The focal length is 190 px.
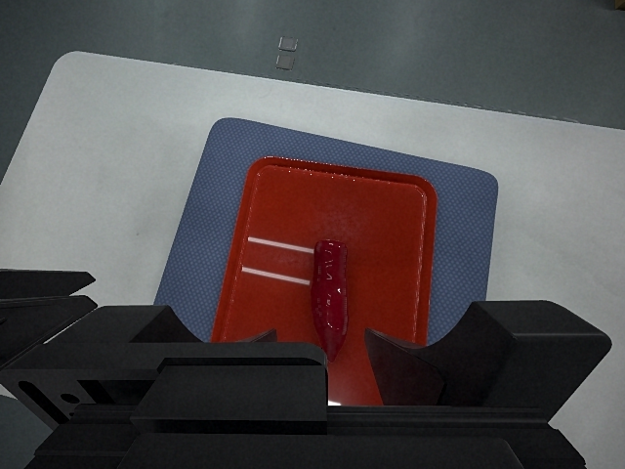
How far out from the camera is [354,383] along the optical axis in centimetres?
21.6

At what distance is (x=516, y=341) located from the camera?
38 millimetres

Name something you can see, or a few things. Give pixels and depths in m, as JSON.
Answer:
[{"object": "red pepper", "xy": [333, 337], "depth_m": 0.187}]

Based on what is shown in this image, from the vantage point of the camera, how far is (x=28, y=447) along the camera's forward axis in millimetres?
958

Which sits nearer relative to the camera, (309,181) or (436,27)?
(309,181)

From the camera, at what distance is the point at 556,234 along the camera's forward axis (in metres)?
0.294

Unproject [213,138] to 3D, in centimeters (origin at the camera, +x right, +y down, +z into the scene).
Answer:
(-15.4, -15.0, 30.1)

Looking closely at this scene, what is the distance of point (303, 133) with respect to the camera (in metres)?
0.299

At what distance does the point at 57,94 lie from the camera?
36.6cm

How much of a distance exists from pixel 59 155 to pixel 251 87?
36.7cm

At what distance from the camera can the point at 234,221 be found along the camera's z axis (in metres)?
0.280

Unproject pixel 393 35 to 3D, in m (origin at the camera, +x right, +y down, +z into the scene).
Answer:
(0.509, -1.255, 1.220)

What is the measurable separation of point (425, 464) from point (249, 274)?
0.772 ft

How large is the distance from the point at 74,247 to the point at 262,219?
0.341 metres

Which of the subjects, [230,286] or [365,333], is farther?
[230,286]

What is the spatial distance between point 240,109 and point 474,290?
46.1cm

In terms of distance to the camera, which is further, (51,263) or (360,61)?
(360,61)

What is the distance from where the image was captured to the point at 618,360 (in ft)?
0.874
